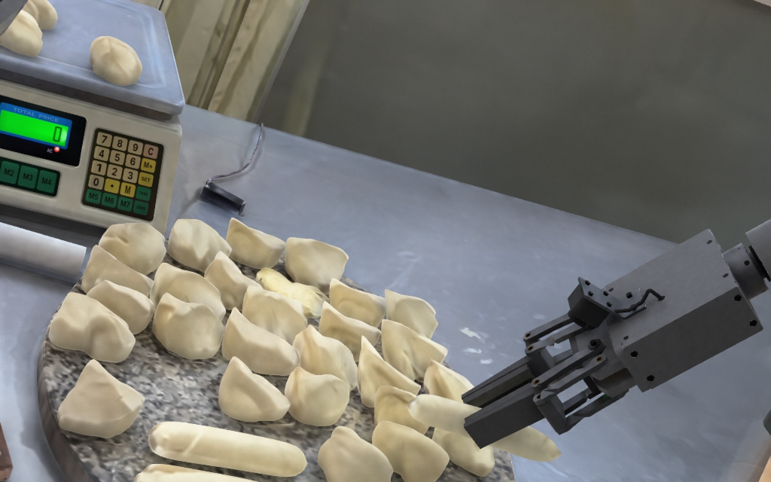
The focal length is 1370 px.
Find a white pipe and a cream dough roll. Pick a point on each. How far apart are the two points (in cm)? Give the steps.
White pipe: at (40, 247), depth ≈ 111.0 cm
Cream dough roll: at (198, 437), depth ≈ 94.6 cm
Gap across the image ≈ 19.9 cm
Depth gap = 111.0 - 94.6 = 16.4 cm
Distance = sqrt(gap across the image^2 + depth gap^2) = sqrt(19.9^2 + 16.4^2) = 25.8 cm
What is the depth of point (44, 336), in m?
1.02
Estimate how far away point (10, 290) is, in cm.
108.2
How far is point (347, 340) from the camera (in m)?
1.15
